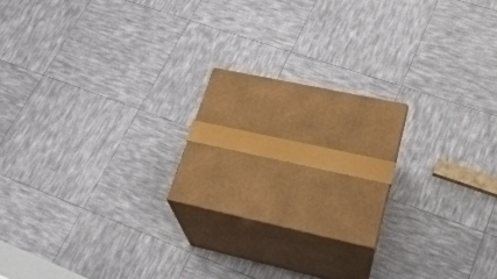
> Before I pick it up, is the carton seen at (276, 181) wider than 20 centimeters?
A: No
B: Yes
B
